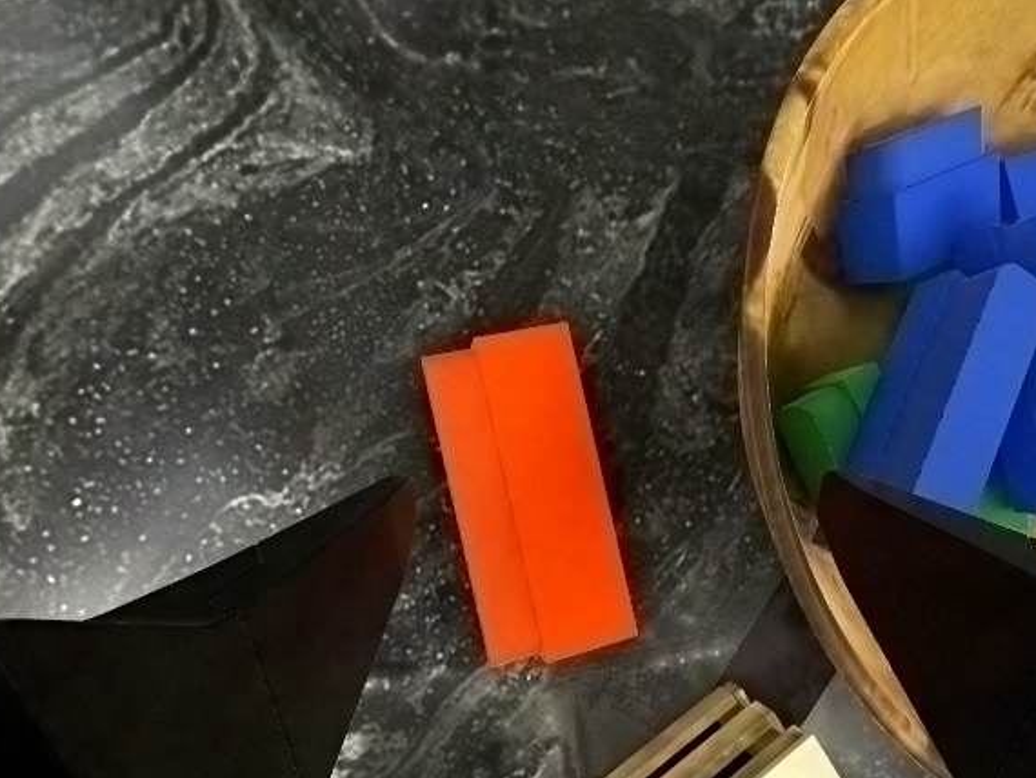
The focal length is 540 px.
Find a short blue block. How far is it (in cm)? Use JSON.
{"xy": [898, 206], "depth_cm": 23.6}
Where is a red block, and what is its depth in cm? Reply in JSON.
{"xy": [544, 486], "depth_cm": 21.0}
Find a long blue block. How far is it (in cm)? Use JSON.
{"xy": [944, 395], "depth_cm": 20.2}
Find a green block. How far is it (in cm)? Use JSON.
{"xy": [822, 418], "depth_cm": 23.4}
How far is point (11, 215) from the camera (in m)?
0.206
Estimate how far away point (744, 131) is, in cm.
27.3
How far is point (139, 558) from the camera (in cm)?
20.9
